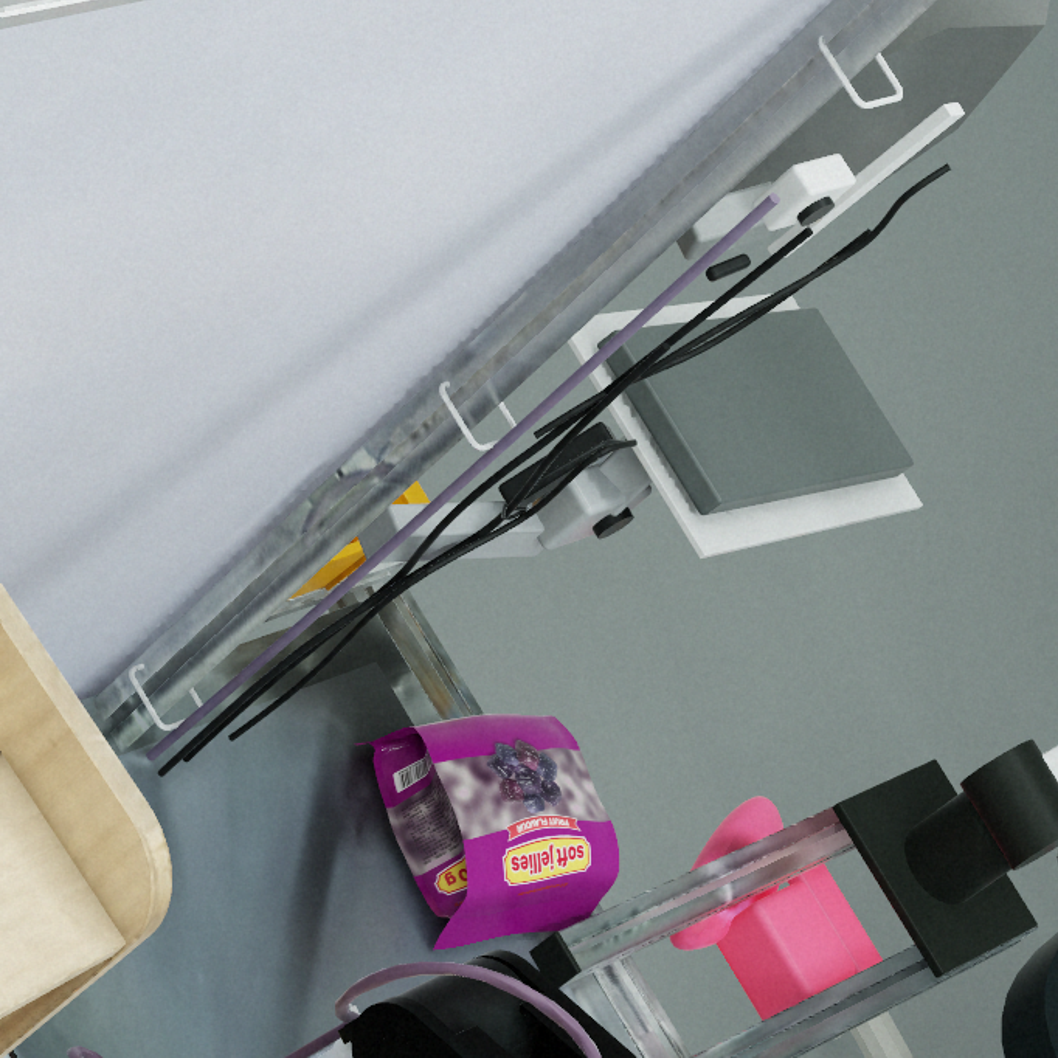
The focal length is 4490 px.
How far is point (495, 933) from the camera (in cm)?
291.2
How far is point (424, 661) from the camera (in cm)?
301.9
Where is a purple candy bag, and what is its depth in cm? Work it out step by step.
Pixel: (514, 801)
Edges: (459, 718), (540, 932)
Size in the image = √((540 - 459)² + (932 - 718)²) = 229 px
True size ≈ 15.3 cm
Depth = focal length × true size / size in the image = 4490 × 15.3 / 229 = 300.0 cm
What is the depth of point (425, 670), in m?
3.016
